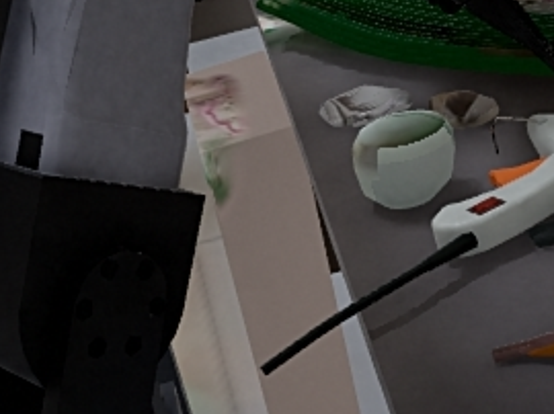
Q1. I'm trying to tell which is farther from the camera, pixel (48, 318) or pixel (540, 177).
A1. Pixel (540, 177).

Q2. what is distance of pixel (83, 371) to the camera
A2. About 33.0 centimeters.

Q3. Which of pixel (54, 367) and the white hot glue gun near (532, 191) is at the greater distance from the camera?
A3. The white hot glue gun near (532, 191).

Q4. Depth estimate for pixel (442, 23), please.
A4. About 80.7 centimeters.

Q5. Tell me if pixel (425, 164) is nearer to the camera than 30 centimeters.
A5. No.

Q6. I'd like the distance from the camera to pixel (452, 60).
A6. About 77.3 centimeters.

